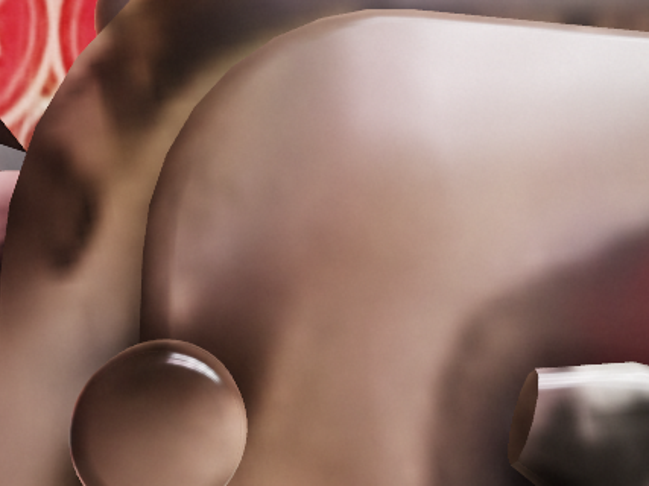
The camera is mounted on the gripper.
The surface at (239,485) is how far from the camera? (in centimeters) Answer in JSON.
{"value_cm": 11.0}

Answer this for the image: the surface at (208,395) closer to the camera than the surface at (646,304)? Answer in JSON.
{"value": true}

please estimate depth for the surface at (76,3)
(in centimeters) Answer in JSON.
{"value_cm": 21.5}

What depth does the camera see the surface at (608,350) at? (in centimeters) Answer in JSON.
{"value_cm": 12.2}

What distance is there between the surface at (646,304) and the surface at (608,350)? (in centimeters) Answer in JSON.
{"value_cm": 1.2}

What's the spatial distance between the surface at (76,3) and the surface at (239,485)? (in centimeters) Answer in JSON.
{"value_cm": 18.0}

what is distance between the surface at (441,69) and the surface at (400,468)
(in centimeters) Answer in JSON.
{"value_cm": 7.7}

